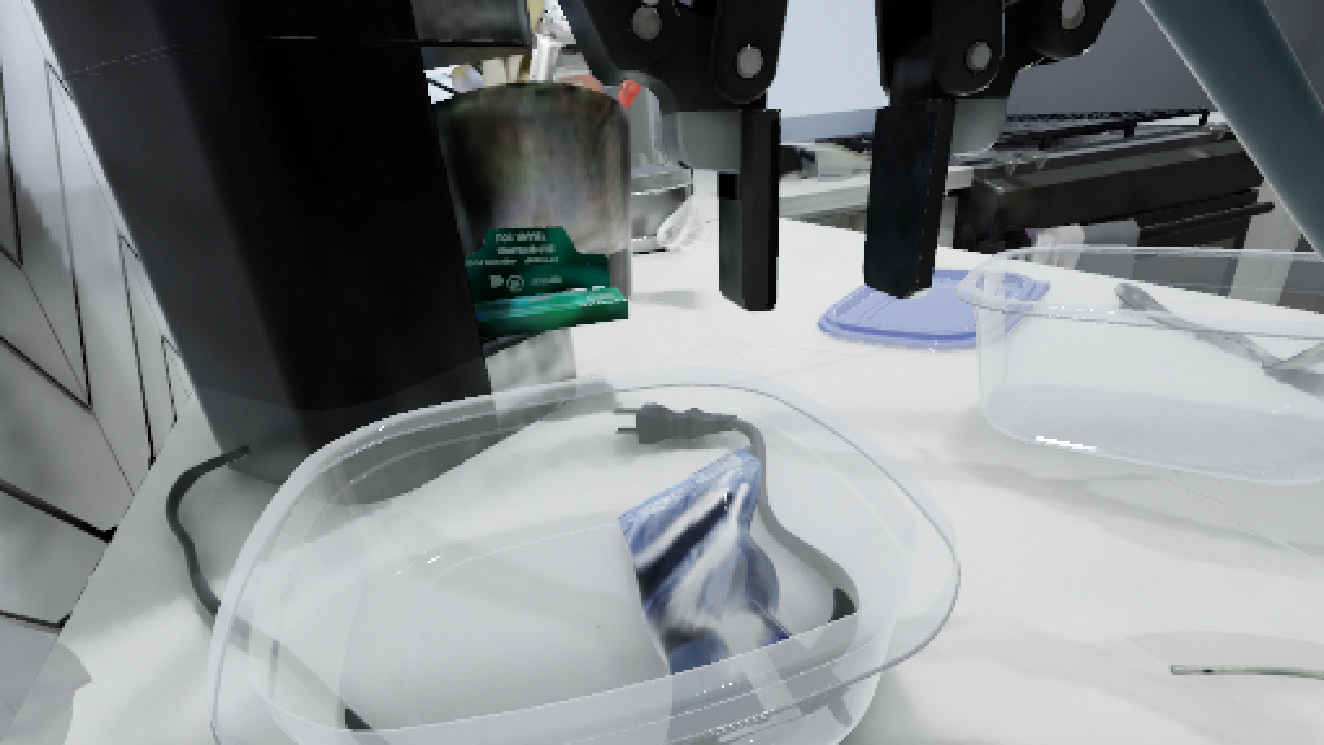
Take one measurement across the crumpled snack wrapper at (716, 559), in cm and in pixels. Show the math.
Real size ≈ 4.1 cm
Edges: (636, 579), (763, 548)
Size in pixels = √((763 - 636)² + (579 - 548)²) = 131 px
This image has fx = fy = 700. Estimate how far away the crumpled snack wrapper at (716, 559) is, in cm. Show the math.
Distance = focal length · real size / size in pixels = 700 · 4.1 / 131 = 21.9 cm
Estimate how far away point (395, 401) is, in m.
0.291
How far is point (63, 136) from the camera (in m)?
0.361
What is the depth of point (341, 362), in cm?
27.3
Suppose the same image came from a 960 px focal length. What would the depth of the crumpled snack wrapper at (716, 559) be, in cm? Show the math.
Distance = focal length · real size / size in pixels = 960 · 4.1 / 131 = 30.0 cm
